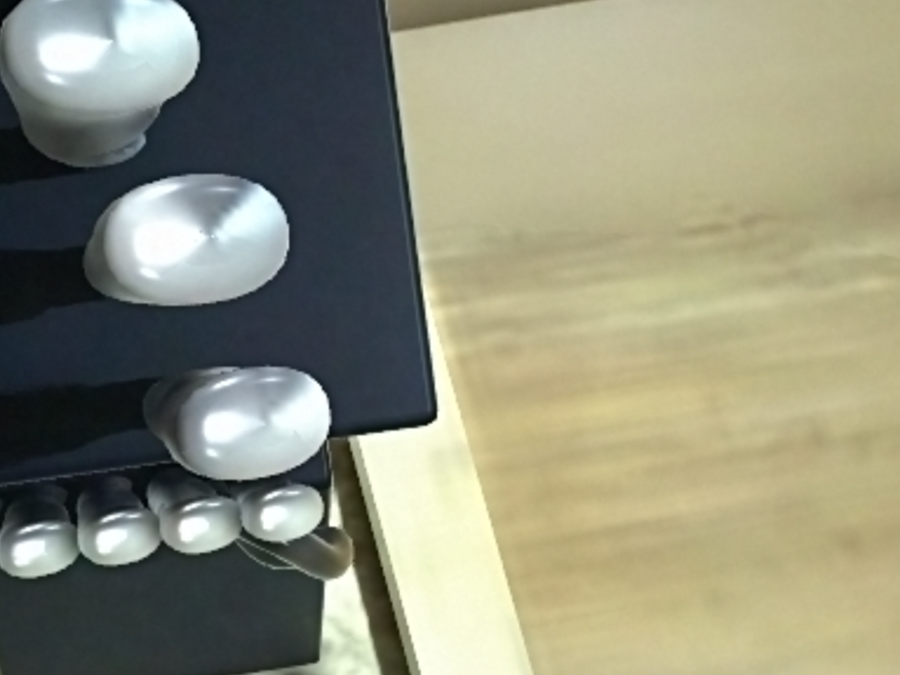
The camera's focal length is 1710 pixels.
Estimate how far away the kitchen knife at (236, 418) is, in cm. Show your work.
Physical size ~ 1.6 cm
Edge pixels: (236, 366), (236, 479)
Size in pixels = 479 - 366 = 113 px
Depth = focal length * physical size / size in pixels = 1710 * 1.6 / 113 = 24.2 cm
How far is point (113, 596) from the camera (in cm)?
43.3
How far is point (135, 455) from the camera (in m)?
0.358
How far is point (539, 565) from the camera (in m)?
0.495
